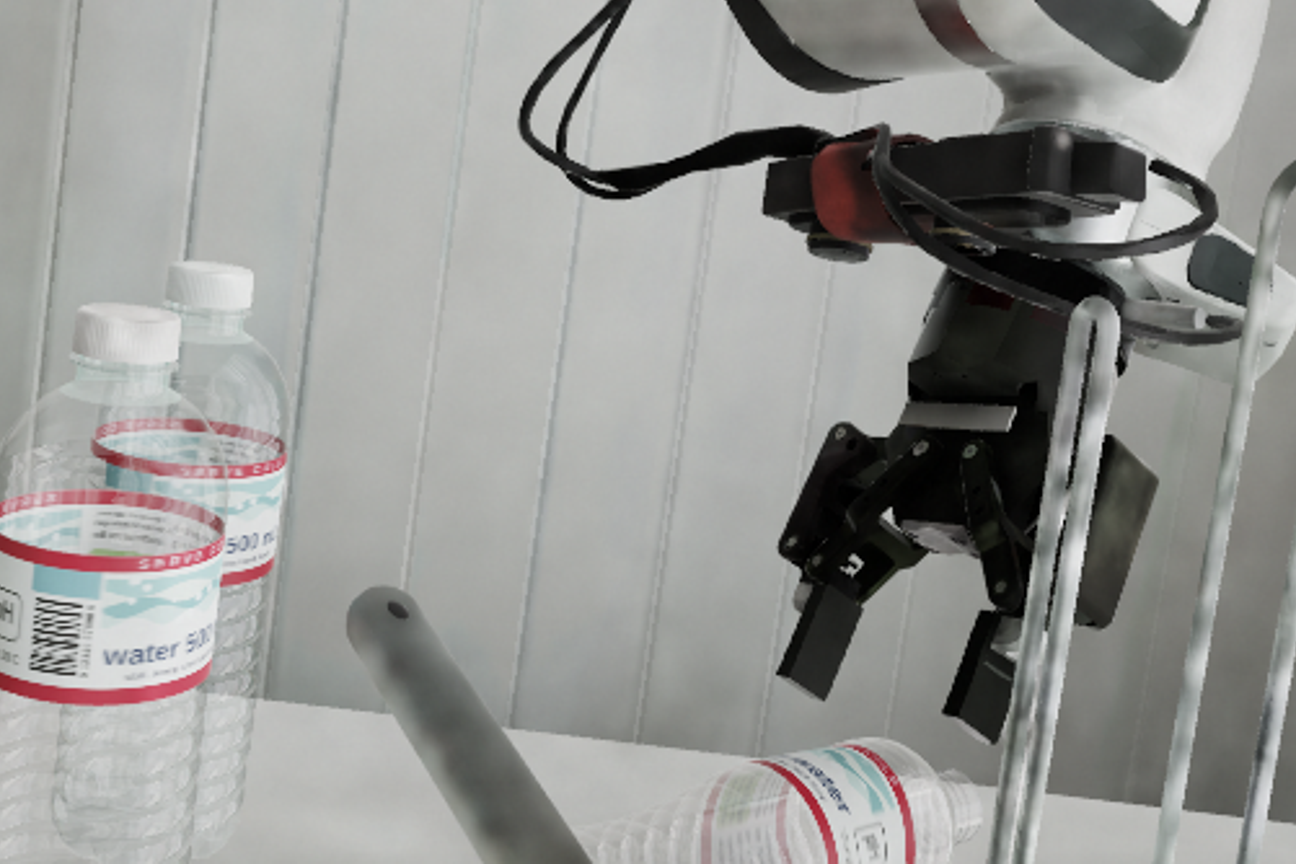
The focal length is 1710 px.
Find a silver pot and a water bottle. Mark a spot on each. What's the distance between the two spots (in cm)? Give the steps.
Silver pot: pixel (428, 702), depth ~ 47.2 cm
Water bottle: pixel (94, 482), depth ~ 43.4 cm
Gap across the image ~ 10.3 cm
Depth gap = 47.2 - 43.4 = 3.8 cm
Straight-line distance = sqrt(gap across the image**2 + depth gap**2) = sqrt(10.3**2 + 3.8**2) = 11.0 cm
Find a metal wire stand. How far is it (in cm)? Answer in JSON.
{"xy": [1294, 580], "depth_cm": 44.5}
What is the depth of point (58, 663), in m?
0.44
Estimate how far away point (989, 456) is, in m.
0.60
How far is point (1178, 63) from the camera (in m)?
0.62
